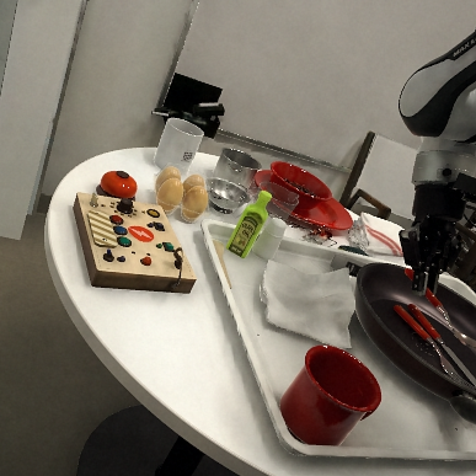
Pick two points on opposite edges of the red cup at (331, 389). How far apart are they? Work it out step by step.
Physical size: about 11.3 cm
Endpoints: (291, 430), (360, 361)
Apparent size = sqrt((360 - 291)^2 + (430 - 361)^2) = 98 px
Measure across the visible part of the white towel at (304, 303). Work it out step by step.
Physical size: about 13.9 cm
Endpoints: (260, 299), (355, 308)
Apparent size = sqrt((355 - 260)^2 + (308 - 299)^2) = 95 px
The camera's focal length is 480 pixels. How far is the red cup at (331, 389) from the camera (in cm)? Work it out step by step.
Depth = focal length * physical size / apparent size = 480 * 11.3 / 98 = 55.3 cm
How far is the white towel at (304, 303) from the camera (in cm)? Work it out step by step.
Depth = focal length * physical size / apparent size = 480 * 13.9 / 95 = 70.2 cm
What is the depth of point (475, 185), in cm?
65.1
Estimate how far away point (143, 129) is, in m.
1.900
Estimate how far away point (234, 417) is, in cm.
53.2
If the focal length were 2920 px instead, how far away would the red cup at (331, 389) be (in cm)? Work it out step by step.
Depth = focal length * physical size / apparent size = 2920 * 11.3 / 98 = 336.7 cm
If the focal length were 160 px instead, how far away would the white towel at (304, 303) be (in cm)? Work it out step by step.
Depth = focal length * physical size / apparent size = 160 * 13.9 / 95 = 23.4 cm
